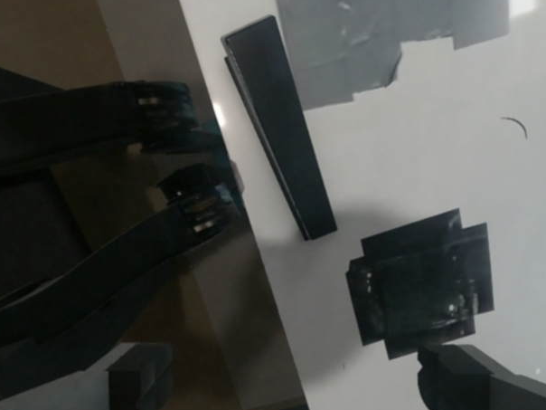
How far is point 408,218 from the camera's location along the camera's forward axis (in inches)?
9.56

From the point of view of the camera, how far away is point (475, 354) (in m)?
0.066

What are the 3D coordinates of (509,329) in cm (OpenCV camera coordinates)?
(26.5, 14.1, 26.8)

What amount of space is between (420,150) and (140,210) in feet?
3.240

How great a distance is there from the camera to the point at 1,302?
0.443 m

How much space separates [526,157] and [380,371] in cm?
26.4

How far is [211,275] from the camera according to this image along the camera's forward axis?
3.396ft

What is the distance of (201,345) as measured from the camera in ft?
3.579

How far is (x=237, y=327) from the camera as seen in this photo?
1080 mm

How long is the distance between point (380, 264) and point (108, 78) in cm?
104.6

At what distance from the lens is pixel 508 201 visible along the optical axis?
0.796 ft

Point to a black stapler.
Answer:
(313, 211)

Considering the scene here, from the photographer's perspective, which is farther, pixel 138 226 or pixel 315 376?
pixel 138 226

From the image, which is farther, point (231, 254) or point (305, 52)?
point (231, 254)

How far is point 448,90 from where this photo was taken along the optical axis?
224 mm

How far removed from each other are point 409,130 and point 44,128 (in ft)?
1.609

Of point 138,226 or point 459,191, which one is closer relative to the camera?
point 459,191

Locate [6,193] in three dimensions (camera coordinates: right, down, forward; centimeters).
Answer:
(-52.3, -1.9, 51.6)
